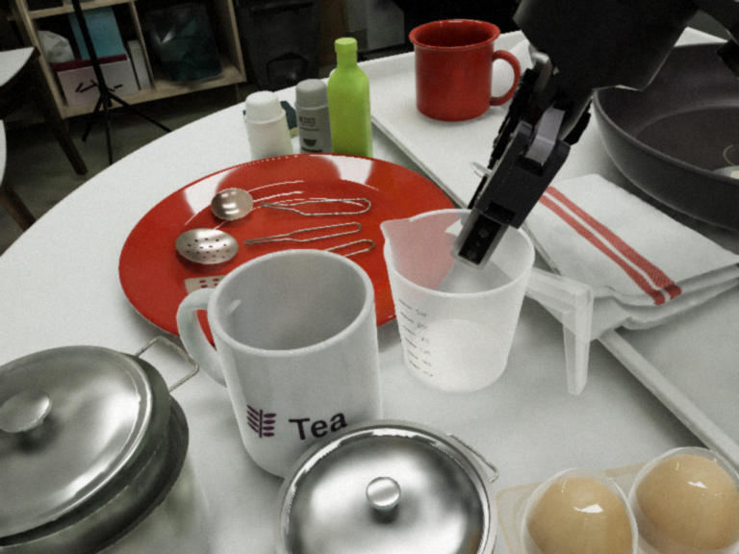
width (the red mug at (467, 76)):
105mm
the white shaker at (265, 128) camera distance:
589mm
